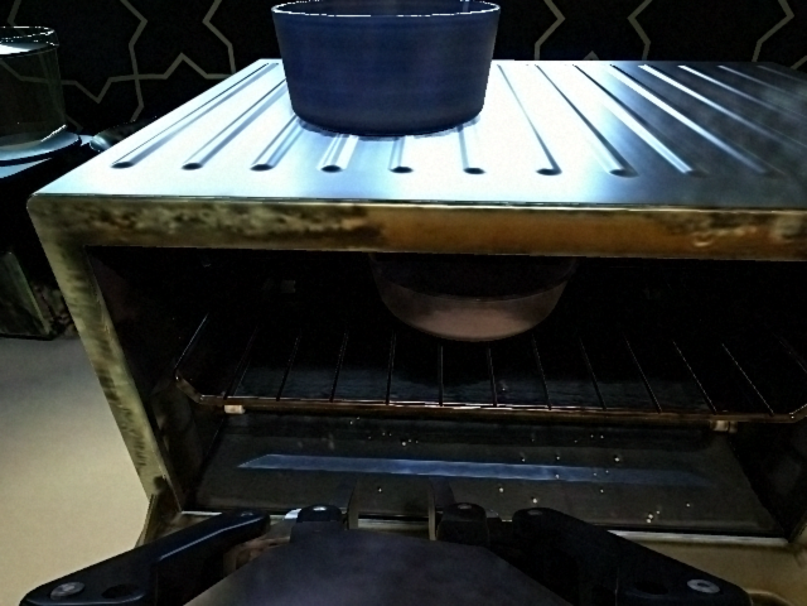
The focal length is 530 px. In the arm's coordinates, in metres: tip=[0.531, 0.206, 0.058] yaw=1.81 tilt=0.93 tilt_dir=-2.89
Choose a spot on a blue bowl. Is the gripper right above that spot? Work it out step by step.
Blue bowl: pixel (336, 85)
Going straight down, the gripper lands: below the picture
Offset right in the picture ≈ -0.025 m
Offset up in the picture ≈ 0.122 m
Picture right, in the arm's axes = (cos(yaw), sin(yaw)) = (cos(1.81), sin(1.81)) = (-0.237, 0.972)
Picture up, in the arm's axes = (-sin(yaw), cos(yaw)) = (-0.972, -0.237)
Move = offset right · picture right + offset up · picture up = -0.025 · (-0.237, 0.972) + 0.122 · (-0.972, -0.237) = (-0.113, -0.053) m
Target = tip + move = (0.531, 0.206) + (-0.113, -0.053) = (0.418, 0.153) m
Distance to move = √((-0.113)² + (-0.053)²) = 0.125 m
Lined up (within 0.02 m)? 0.125 ≥ 0.02, so no
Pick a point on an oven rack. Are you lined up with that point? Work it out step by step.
Oven rack: pixel (460, 408)
Going straight down, the gripper lands: below the picture
Offset right in the picture ≈ 0.029 m
Offset up in the picture ≈ 0.061 m
Picture right, in the arm's axes = (cos(yaw), sin(yaw)) = (cos(1.81), sin(1.81)) = (-0.237, 0.972)
Picture up, in the arm's axes = (-sin(yaw), cos(yaw)) = (-0.972, -0.237)
Move = offset right · picture right + offset up · picture up = 0.029 · (-0.237, 0.972) + 0.061 · (-0.972, -0.237) = (-0.066, 0.014) m
Target = tip + move = (0.531, 0.206) + (-0.066, 0.014) = (0.465, 0.220) m
Distance to move = √((-0.066)² + 0.014²) = 0.067 m
Lined up (within 0.02 m)? 0.067 ≥ 0.02, so no
